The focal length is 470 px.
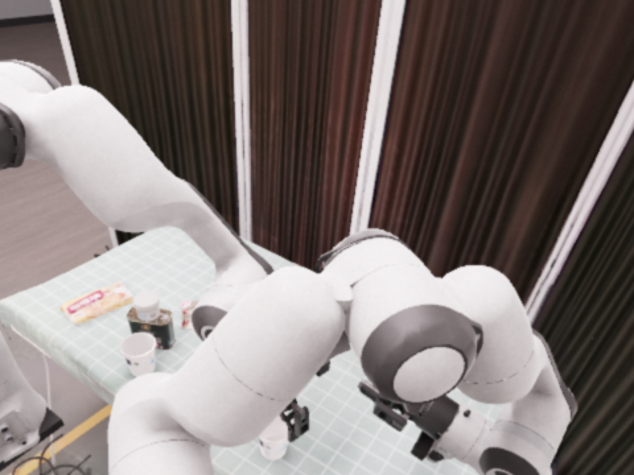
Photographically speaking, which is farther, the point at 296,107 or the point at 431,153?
the point at 296,107

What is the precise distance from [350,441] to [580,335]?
617 mm

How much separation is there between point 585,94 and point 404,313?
86.4 centimetres

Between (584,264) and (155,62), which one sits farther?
(155,62)

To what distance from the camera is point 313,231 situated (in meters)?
1.578

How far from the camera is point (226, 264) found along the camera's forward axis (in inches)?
31.07

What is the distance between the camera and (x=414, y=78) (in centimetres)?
114.6

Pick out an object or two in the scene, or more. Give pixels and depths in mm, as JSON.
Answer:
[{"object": "paper cup", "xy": [140, 358], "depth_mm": 1018}]

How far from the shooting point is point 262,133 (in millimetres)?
1605

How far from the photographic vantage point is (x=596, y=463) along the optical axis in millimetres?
1005

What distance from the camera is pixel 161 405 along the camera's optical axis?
48.5cm

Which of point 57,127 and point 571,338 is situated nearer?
point 57,127

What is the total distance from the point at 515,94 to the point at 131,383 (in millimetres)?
966

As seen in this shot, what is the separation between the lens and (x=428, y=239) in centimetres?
133.0

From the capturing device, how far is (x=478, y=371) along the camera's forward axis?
1.633ft

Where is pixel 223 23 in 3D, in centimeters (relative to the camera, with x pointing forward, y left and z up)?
(148.4, 26.6, 61.9)

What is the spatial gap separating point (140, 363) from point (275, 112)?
856 millimetres

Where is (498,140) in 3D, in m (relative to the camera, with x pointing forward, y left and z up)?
(1.128, -0.432, 0.227)
